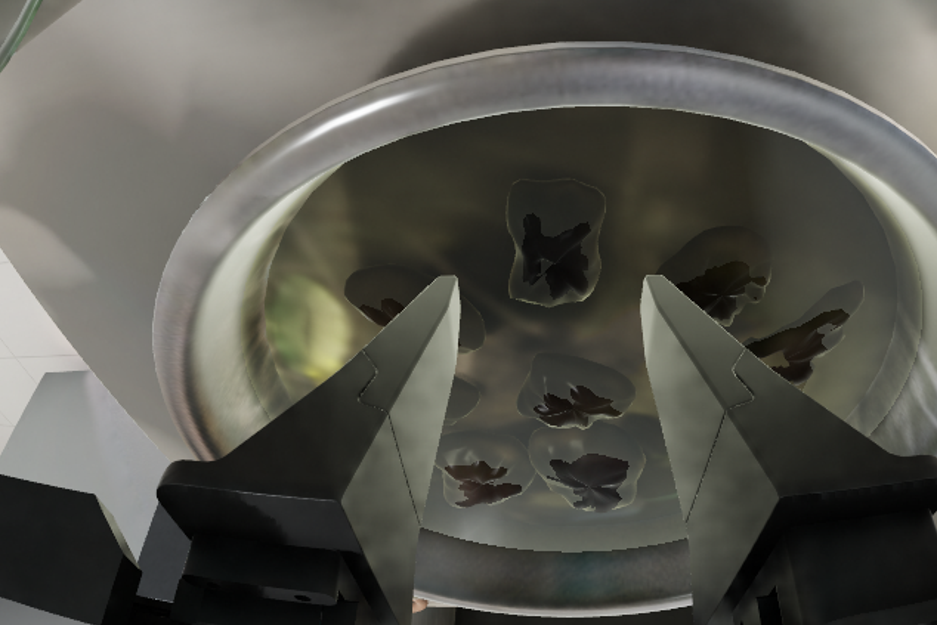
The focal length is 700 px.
> I want to know the distance between the gripper fingertips and the spot at pixel (89, 170).
A: 6.2 inches
B: 3.2 inches
A
